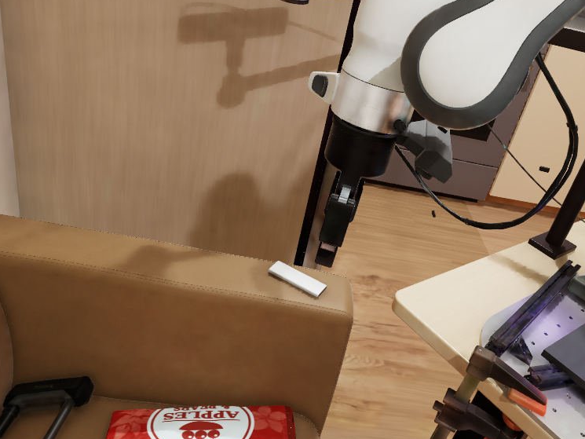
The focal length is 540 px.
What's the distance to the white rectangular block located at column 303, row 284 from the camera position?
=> 84.7 cm
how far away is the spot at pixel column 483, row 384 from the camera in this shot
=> 69.8 cm
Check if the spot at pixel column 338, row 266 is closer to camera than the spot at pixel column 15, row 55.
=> no
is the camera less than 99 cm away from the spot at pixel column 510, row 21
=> yes
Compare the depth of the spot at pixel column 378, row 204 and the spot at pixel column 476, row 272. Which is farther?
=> the spot at pixel column 378, row 204
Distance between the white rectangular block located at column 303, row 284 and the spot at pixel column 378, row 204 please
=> 179.6 cm
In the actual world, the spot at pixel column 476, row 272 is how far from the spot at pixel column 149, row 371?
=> 57.0 cm
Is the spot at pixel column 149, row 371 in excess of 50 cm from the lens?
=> yes
